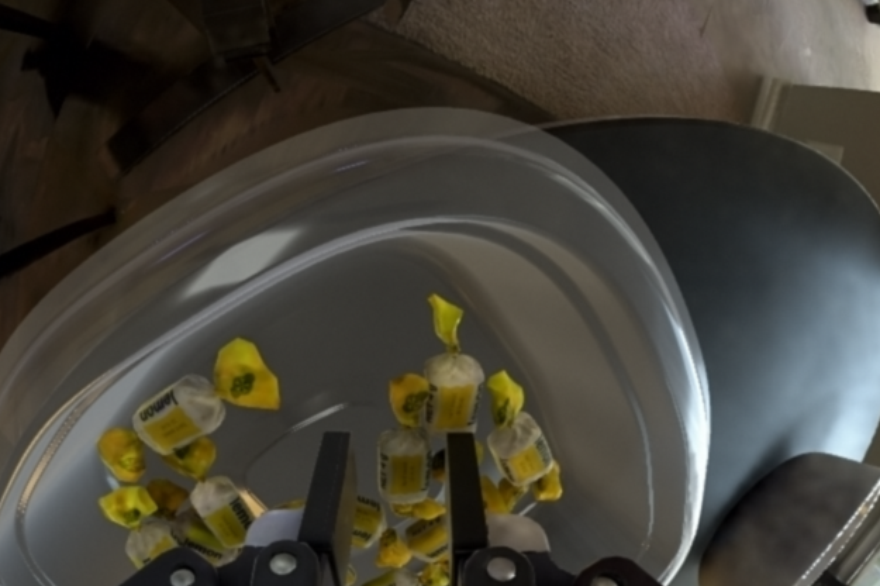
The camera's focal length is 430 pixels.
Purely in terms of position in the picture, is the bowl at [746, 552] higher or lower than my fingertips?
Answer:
lower
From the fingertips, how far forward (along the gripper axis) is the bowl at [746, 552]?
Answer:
0.019 metres
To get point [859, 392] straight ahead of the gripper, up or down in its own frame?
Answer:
down
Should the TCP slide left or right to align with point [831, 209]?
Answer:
right
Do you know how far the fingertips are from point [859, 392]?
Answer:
0.431 metres
